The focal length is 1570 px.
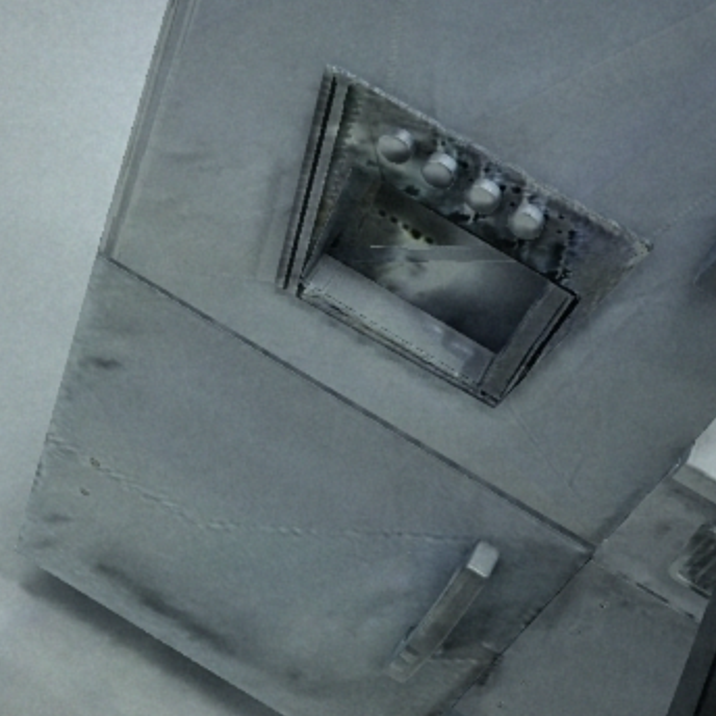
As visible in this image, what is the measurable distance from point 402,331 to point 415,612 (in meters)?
0.195

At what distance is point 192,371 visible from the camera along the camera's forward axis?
0.729m

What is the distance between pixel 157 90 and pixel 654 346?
0.708 ft

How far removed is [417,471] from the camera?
70.7 cm

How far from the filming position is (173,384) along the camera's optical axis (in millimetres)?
743

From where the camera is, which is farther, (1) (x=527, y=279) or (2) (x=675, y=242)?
(1) (x=527, y=279)

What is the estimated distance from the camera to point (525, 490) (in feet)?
2.245

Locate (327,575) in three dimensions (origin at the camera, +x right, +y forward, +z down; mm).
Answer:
(-15, 800, 111)

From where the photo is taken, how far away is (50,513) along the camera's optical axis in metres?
0.882

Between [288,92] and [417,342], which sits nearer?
[288,92]

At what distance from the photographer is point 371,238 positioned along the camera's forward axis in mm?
645

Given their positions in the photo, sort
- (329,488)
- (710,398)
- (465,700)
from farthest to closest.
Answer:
1. (465,700)
2. (329,488)
3. (710,398)

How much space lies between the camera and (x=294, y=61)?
0.571m

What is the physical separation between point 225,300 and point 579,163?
0.196 metres

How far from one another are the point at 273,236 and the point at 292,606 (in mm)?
268

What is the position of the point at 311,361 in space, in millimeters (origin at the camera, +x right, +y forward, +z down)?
(-21, 686, 1)

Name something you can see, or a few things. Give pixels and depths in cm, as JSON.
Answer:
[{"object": "toy cabinet door", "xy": [321, 560], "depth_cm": 79.3}]

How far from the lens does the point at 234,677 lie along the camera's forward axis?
3.025 feet
